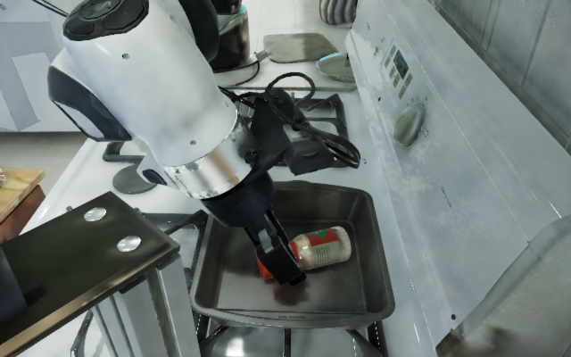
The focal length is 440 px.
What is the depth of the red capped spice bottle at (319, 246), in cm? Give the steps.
Real span ≈ 4.3 cm
Edge pixels: (316, 231), (324, 265)
Span in pixels = sqrt((324 - 316)^2 + (265 - 231)^2) = 35 px
Distance = focal length * real span / span in pixels = 440 * 4.3 / 35 = 54.1 cm
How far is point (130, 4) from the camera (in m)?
0.317
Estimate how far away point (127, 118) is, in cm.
35.1
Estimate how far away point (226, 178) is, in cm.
39.8
